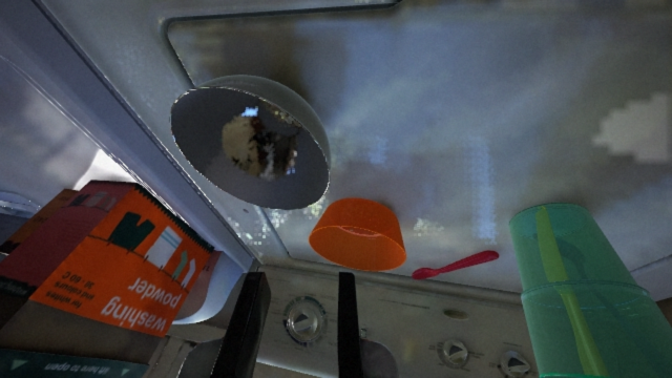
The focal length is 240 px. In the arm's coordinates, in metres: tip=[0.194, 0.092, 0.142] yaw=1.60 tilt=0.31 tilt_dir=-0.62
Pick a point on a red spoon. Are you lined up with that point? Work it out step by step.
Red spoon: at (484, 254)
Going straight down, the gripper lands at: (351, 101)
Offset right in the picture ≈ 0.190 m
Offset up in the picture ≈ -0.196 m
Picture right, in the arm's axes = (cos(yaw), sin(yaw)) = (cos(1.60), sin(1.60)) = (-0.029, 1.000)
Picture up, in the arm's axes = (-sin(yaw), cos(yaw)) = (-1.000, -0.029)
Move = offset right × picture right + offset up × picture up = 0.190 × (-0.029, 1.000) + (-0.196) × (-1.000, -0.029) = (0.190, 0.196) m
Target = tip + move = (0.194, 0.092) + (0.190, 0.196) = (0.384, 0.288) m
Distance to move = √(0.190² + 0.196²) = 0.273 m
Lined up (within 0.02 m)? 0.273 ≥ 0.02, so no
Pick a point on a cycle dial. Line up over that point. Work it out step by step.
Cycle dial: at (313, 318)
Going straight down, the gripper lands at: (351, 101)
Offset right in the picture ≈ -0.037 m
Offset up in the picture ≈ -0.410 m
Picture right, in the arm's axes = (cos(yaw), sin(yaw)) = (cos(1.60), sin(1.60)) = (-0.029, 1.000)
Picture up, in the arm's axes = (-sin(yaw), cos(yaw)) = (-1.000, -0.029)
Move = offset right × picture right + offset up × picture up = -0.037 × (-0.029, 1.000) + (-0.410) × (-1.000, -0.029) = (0.411, -0.025) m
Target = tip + move = (0.194, 0.092) + (0.411, -0.025) = (0.605, 0.067) m
Distance to move = √(0.411² + (-0.025)²) = 0.412 m
Lined up before moving (within 0.02 m)? 0.412 ≥ 0.02, so no
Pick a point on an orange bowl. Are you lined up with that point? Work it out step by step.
Orange bowl: at (378, 223)
Going straight down, the gripper lands at: (351, 101)
Offset right in the picture ≈ 0.042 m
Offset up in the picture ≈ -0.114 m
Picture right, in the arm's axes = (cos(yaw), sin(yaw)) = (cos(1.60), sin(1.60)) = (-0.029, 1.000)
Picture up, in the arm's axes = (-sin(yaw), cos(yaw)) = (-1.000, -0.029)
Move = offset right × picture right + offset up × picture up = 0.042 × (-0.029, 1.000) + (-0.114) × (-1.000, -0.029) = (0.113, 0.045) m
Target = tip + move = (0.194, 0.092) + (0.113, 0.045) = (0.307, 0.137) m
Distance to move = √(0.113² + 0.045²) = 0.122 m
Lined up (within 0.02 m)? 0.122 ≥ 0.02, so no
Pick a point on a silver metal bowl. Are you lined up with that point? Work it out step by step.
Silver metal bowl: at (212, 121)
Going straight down, the gripper lands at: (351, 101)
Offset right in the picture ≈ -0.114 m
Offset up in the picture ≈ -0.016 m
Picture right, in the arm's axes = (cos(yaw), sin(yaw)) = (cos(1.60), sin(1.60)) = (-0.029, 1.000)
Picture up, in the arm's axes = (-sin(yaw), cos(yaw)) = (-1.000, -0.029)
Move = offset right × picture right + offset up × picture up = -0.114 × (-0.029, 1.000) + (-0.016) × (-1.000, -0.029) = (0.019, -0.114) m
Target = tip + move = (0.194, 0.092) + (0.019, -0.114) = (0.213, -0.022) m
Distance to move = √(0.019² + (-0.114)²) = 0.116 m
Lined up (within 0.02 m)? 0.116 ≥ 0.02, so no
